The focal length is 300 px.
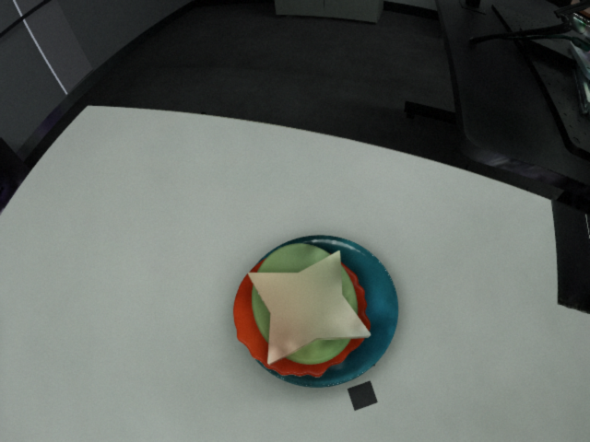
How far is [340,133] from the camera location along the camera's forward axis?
1360mm

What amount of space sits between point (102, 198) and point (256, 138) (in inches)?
6.52

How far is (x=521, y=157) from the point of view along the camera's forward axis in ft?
0.764

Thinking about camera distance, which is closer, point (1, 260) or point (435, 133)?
point (1, 260)

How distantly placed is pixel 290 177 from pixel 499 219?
0.179m

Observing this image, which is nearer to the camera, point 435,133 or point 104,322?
point 104,322

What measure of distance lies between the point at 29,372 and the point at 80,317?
0.084m

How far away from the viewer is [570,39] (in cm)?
24.1

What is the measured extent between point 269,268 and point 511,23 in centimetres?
68.7

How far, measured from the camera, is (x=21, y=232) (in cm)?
24.5

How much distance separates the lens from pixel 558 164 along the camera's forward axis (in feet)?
0.742

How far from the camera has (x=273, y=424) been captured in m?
0.149

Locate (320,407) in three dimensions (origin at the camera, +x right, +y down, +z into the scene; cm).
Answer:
(1.5, 11.0, 15.3)

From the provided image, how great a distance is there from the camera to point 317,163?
0.824 ft

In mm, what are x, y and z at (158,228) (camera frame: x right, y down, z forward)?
(-113, 6, 229)

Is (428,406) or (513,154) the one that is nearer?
(428,406)

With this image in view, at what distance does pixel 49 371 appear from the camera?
6.50 inches
